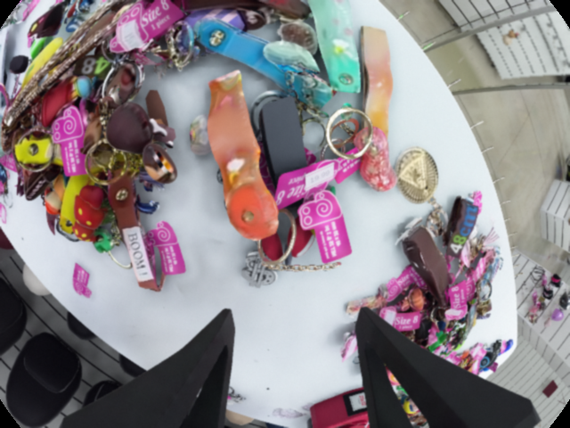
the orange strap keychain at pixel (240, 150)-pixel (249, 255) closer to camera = The orange strap keychain at pixel (240, 150).
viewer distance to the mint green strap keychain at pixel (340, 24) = 10.8 cm.
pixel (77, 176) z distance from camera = 12.0 cm.
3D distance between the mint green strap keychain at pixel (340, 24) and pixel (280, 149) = 9.0 cm.
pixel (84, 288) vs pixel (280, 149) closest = Pixel (280, 149).
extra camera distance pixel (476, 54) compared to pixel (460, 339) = 40.8 cm.
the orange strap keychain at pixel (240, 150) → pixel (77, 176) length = 12.5 cm.
